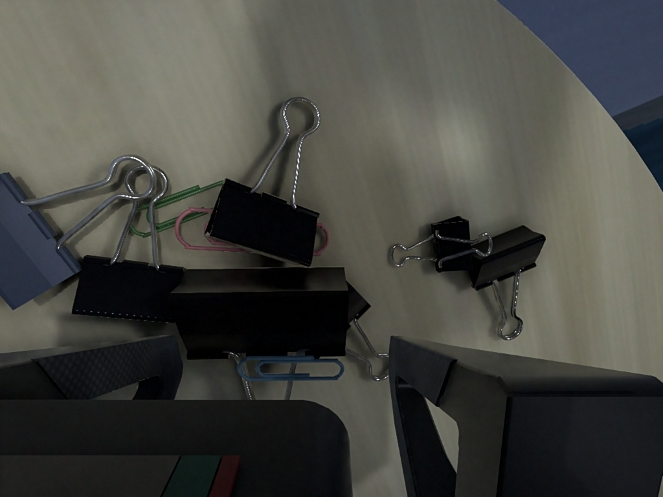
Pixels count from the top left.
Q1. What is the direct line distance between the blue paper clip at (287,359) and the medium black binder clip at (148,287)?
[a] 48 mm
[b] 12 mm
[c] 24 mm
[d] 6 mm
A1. a

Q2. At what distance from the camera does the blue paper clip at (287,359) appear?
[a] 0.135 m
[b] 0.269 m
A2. a

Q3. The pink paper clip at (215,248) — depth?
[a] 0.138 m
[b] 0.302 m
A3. a

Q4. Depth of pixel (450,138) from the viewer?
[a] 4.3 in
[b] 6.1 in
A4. b

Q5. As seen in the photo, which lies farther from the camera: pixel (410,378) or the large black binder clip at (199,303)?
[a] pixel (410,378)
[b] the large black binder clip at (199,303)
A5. b

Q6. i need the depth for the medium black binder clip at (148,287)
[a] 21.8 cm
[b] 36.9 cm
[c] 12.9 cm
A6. c

